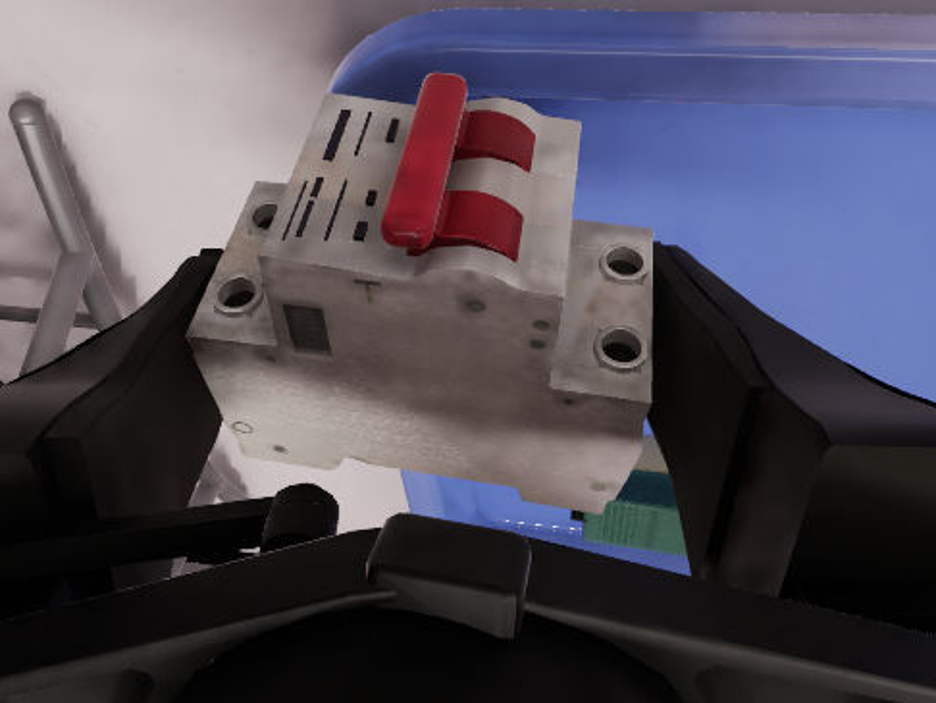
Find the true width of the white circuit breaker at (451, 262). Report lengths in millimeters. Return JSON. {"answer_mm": 75}
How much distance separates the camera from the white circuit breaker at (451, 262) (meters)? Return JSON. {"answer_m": 0.113}
